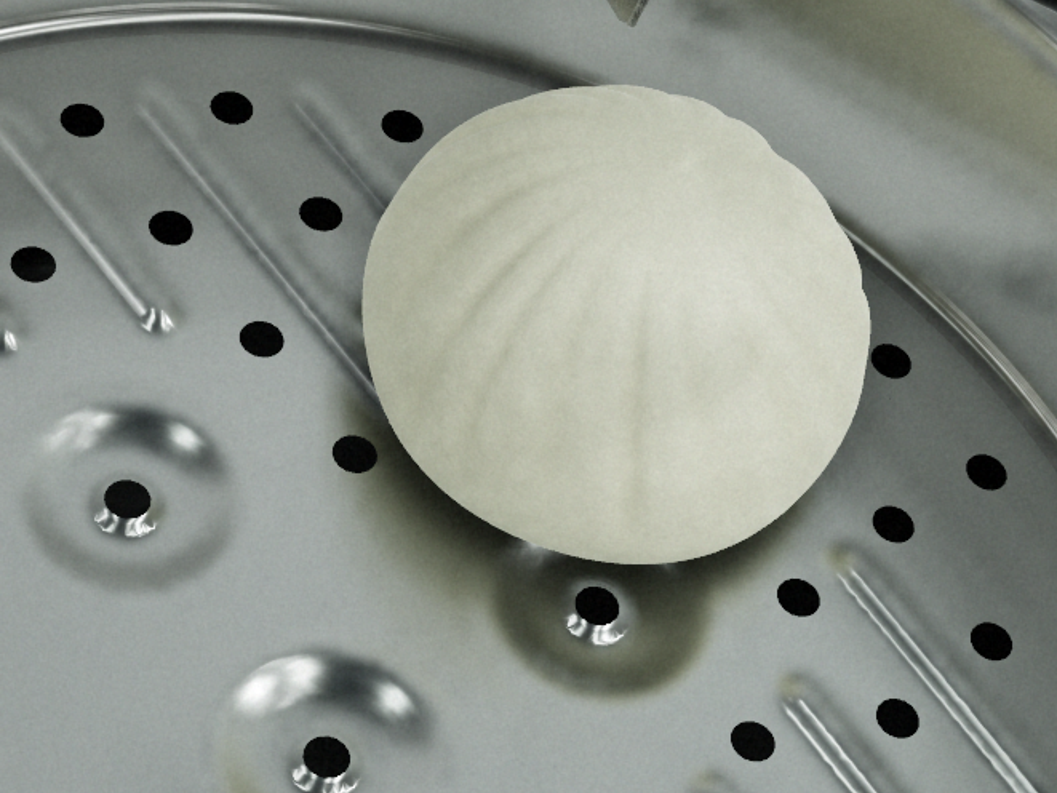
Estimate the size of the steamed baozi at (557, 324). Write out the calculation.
Actual span ≈ 7.7 cm
Endpoints: (363, 324), (869, 324)
Span in pixels = 869 - 363 = 506 px
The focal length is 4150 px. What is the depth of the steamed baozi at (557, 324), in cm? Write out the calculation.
Distance = focal length × actual span / span in pixels = 4150 × 7.7 / 506 = 63.2 cm
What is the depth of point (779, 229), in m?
0.618
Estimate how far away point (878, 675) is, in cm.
63.5
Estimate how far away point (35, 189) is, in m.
0.646
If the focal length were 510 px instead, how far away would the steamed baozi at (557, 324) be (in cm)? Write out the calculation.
Distance = focal length × actual span / span in pixels = 510 × 7.7 / 506 = 7.8 cm
